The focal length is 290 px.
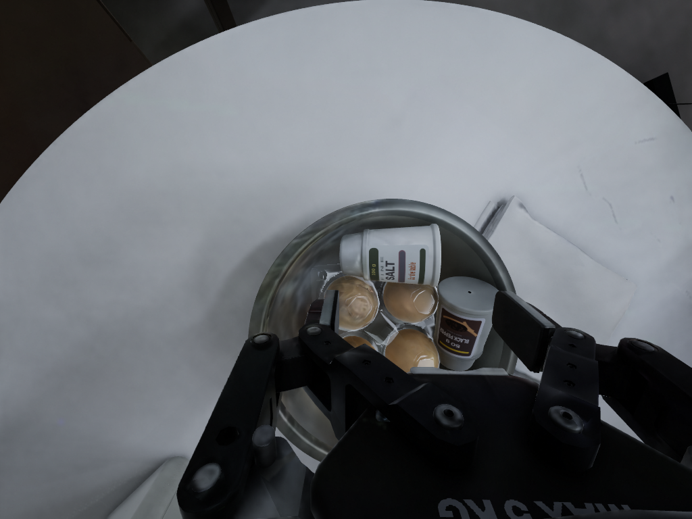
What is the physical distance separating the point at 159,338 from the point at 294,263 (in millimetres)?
160

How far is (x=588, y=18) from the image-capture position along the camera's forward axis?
107.5cm

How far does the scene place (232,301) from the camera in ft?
0.86

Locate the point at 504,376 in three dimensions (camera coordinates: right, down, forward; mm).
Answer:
(48, 36, 87)

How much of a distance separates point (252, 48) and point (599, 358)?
1.022ft

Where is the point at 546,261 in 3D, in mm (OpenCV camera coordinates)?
(195, 2, 280)

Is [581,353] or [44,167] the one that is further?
[44,167]

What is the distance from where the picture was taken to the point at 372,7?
0.26 meters

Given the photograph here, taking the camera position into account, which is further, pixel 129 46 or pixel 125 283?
pixel 129 46

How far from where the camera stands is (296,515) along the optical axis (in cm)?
5.7

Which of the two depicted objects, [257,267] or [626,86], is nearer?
[257,267]

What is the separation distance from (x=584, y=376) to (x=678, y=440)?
3.4 centimetres

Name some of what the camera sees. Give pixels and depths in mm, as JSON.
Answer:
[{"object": "white toy salt shaker", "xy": [419, 253], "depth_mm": 187}, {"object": "grey toy pepper shaker", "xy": [474, 316], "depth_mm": 195}]

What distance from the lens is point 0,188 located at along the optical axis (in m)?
0.72

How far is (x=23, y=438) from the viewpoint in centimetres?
24.8

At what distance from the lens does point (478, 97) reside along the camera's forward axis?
0.28 metres

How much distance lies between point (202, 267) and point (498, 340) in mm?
255

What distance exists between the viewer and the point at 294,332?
242 mm
